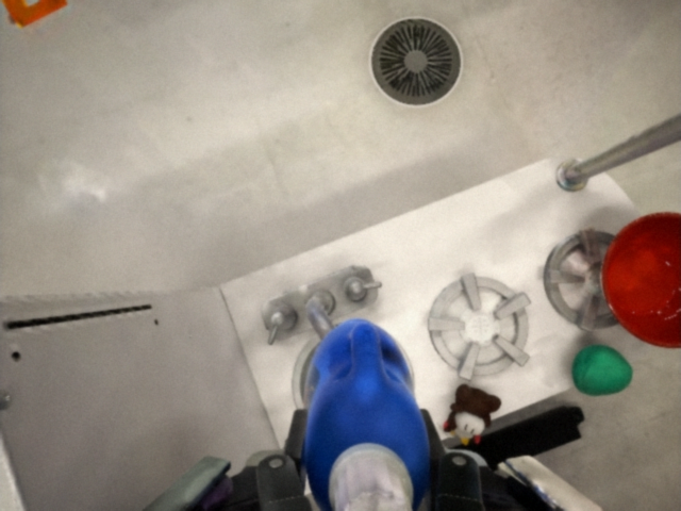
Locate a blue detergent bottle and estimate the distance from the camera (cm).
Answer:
(360, 390), 13.3 cm

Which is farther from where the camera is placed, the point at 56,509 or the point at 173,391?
the point at 173,391

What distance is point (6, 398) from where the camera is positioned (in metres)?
0.180

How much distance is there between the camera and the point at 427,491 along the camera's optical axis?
0.462 feet

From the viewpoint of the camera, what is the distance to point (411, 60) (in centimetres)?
102.3

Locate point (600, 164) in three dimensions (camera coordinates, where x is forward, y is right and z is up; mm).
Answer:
(484, 311, 109)

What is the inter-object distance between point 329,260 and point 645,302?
0.415 metres

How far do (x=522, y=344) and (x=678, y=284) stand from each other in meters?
0.210

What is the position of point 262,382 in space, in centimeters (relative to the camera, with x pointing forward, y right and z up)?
(54.6, -10.5, -17.1)

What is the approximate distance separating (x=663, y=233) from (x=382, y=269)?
14.00 inches

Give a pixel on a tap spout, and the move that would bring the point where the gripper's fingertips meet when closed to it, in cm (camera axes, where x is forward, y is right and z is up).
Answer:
(319, 313), offset (22.7, -2.9, 1.8)

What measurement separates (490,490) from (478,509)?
0.025 m

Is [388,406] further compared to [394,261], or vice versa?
[394,261]

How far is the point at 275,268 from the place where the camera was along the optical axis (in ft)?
1.824

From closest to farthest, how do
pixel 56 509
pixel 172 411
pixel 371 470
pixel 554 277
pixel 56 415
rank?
pixel 371 470 < pixel 56 509 < pixel 56 415 < pixel 172 411 < pixel 554 277

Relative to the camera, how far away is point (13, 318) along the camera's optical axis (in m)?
0.202

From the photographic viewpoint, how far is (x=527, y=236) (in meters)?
0.558

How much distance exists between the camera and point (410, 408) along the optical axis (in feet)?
0.439

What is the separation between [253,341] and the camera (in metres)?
0.550

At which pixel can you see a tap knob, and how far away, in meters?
[282, 314], 0.489 meters

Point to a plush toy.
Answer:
(463,415)
